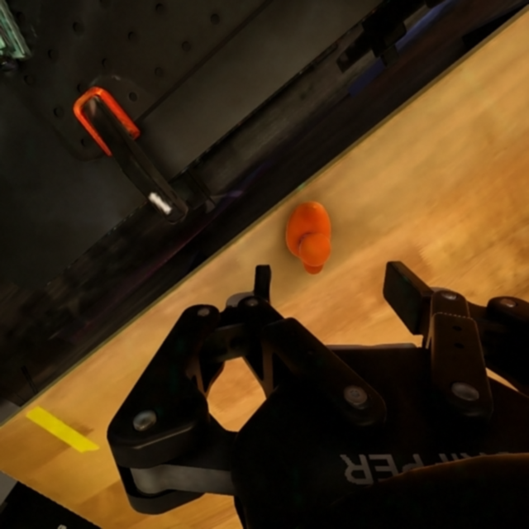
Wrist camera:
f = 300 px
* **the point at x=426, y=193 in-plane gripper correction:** Right 10.0 centimeters; up 2.7 centimeters.
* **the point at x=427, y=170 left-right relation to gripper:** Right.
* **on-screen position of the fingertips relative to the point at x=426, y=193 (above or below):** Below.
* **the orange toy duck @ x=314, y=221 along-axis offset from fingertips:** 7.3 centimeters.
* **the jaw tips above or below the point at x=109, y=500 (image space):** Above.
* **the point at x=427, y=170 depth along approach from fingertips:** 9.9 centimeters.
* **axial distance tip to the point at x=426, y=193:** 9.9 centimeters.
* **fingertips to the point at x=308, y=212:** Left 0.1 centimeters; up 1.8 centimeters; forward 6.9 centimeters.
